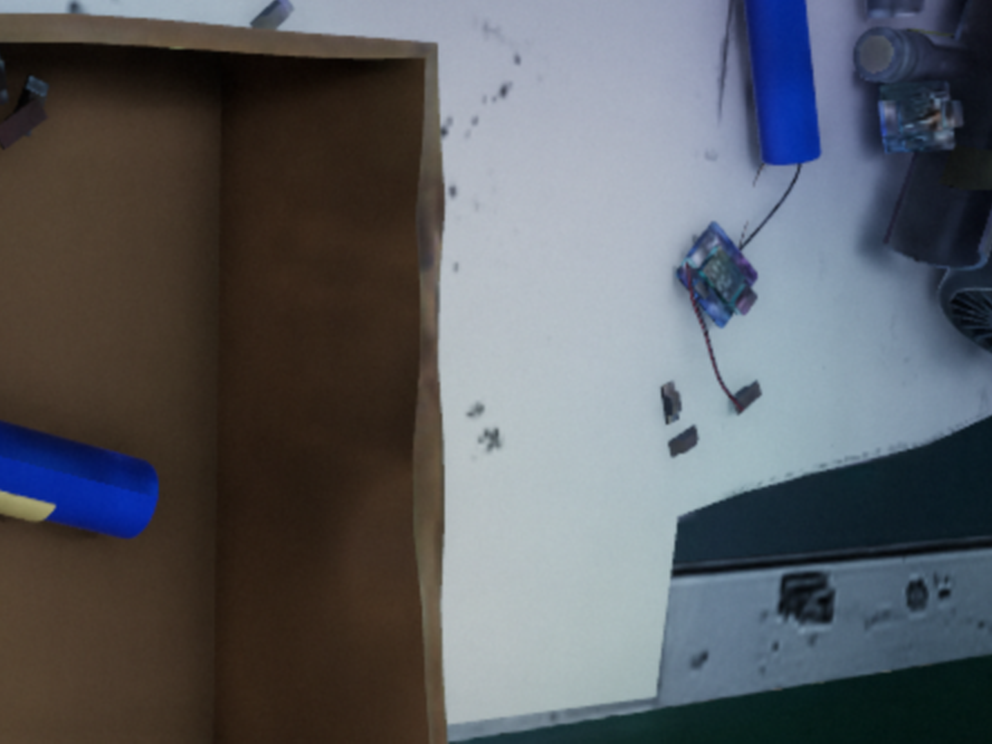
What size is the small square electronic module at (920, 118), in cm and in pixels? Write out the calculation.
Physical size ~ 2.4 cm
Edges: (918, 82), (923, 151)
Apparent size = sqrt((923 - 918)**2 + (151 - 82)**2) = 69 px
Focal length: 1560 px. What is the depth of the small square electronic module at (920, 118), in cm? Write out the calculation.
Distance from the camera = focal length * physical size / apparent size = 1560 * 2.4 / 69 = 54.3 cm
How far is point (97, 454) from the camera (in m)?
0.356
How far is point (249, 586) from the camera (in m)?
0.383
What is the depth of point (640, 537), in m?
0.493
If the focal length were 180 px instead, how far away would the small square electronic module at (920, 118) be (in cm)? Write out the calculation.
Distance from the camera = focal length * physical size / apparent size = 180 * 2.4 / 69 = 6.3 cm
